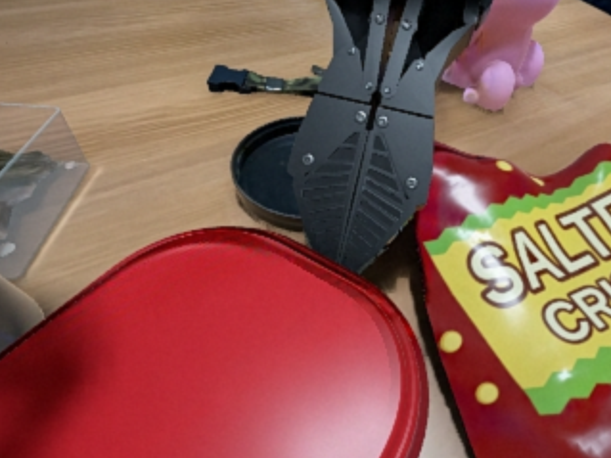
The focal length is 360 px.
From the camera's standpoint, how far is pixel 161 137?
0.947ft

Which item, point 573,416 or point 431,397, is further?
point 431,397

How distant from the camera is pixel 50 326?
126mm

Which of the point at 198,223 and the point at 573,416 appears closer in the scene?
the point at 573,416

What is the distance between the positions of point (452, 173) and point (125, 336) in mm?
152

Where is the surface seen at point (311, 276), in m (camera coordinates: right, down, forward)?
(0.006, 0.018, 0.128)

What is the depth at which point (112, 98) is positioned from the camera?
1.053ft

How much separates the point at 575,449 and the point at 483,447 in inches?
1.36

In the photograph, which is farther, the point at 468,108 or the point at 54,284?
the point at 468,108

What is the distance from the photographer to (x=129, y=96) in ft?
1.057

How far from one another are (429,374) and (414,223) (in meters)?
0.076

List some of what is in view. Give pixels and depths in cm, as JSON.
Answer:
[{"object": "key fob", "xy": [309, 89], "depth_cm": 30.8}]

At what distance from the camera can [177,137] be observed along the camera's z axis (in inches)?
11.34

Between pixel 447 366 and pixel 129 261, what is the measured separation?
0.428 ft

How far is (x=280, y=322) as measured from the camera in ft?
0.387

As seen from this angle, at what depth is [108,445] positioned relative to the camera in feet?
0.335

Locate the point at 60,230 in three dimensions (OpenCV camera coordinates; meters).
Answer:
(-0.125, 0.003, 0.239)

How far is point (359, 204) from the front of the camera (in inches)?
5.76
